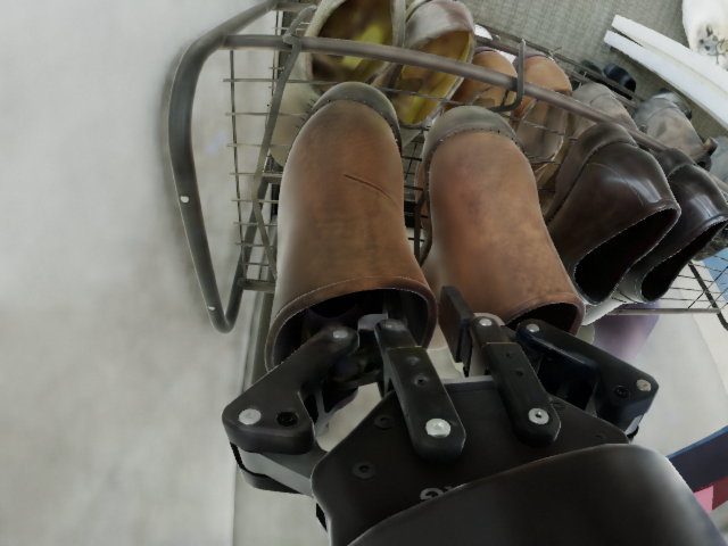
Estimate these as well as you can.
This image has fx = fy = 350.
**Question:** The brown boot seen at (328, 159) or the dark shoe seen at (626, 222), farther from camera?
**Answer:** the dark shoe

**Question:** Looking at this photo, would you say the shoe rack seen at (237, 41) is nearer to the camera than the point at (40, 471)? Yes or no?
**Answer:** no

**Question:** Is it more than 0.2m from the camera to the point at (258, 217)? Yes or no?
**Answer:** yes

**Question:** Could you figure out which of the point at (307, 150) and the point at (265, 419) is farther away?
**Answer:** the point at (307, 150)

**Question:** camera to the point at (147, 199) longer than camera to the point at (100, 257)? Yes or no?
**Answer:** yes

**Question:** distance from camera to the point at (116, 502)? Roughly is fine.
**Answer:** 0.12m

